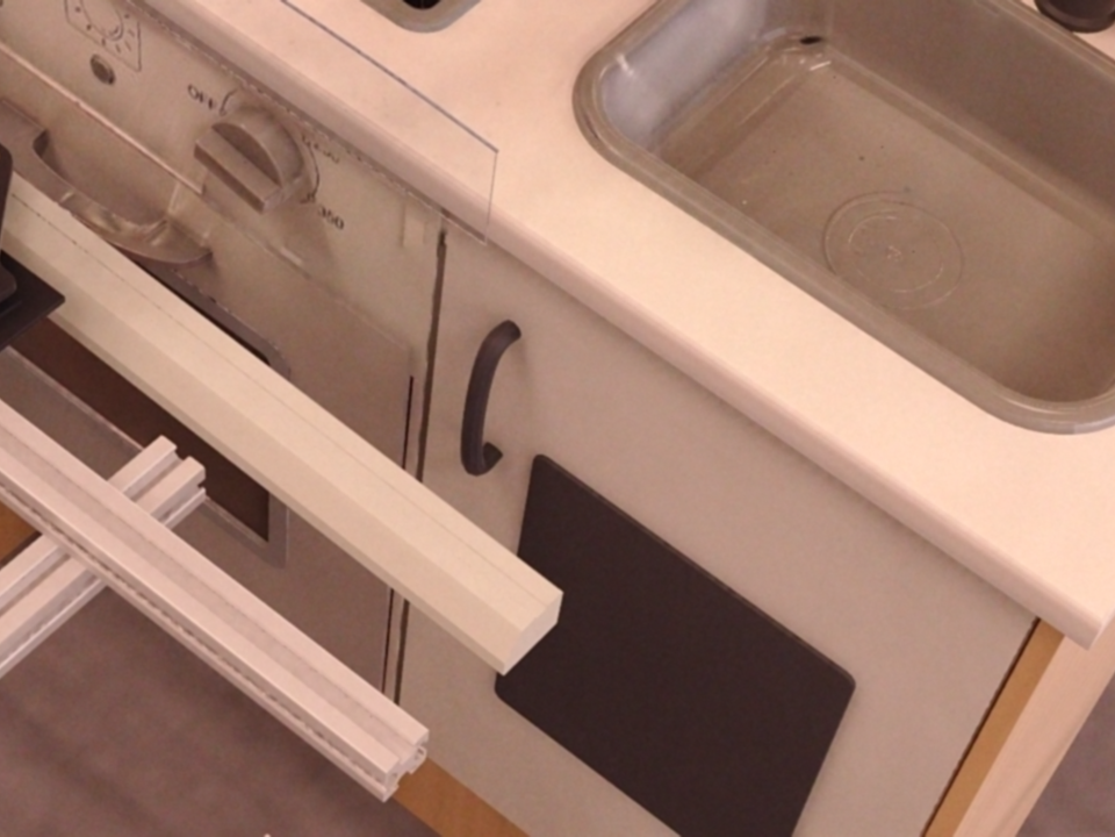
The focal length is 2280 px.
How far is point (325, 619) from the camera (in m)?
1.138
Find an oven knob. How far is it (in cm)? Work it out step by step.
Location: (273, 154)
Endpoints: (218, 120), (292, 195)
Span in pixels = sqrt((292 - 218)^2 + (195 - 120)^2) = 105 px
Real span ≈ 4.0 cm
Depth = focal length * real span / span in pixels = 2280 * 4.0 / 105 = 86.9 cm
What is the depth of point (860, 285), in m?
0.901
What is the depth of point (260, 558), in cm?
113.9
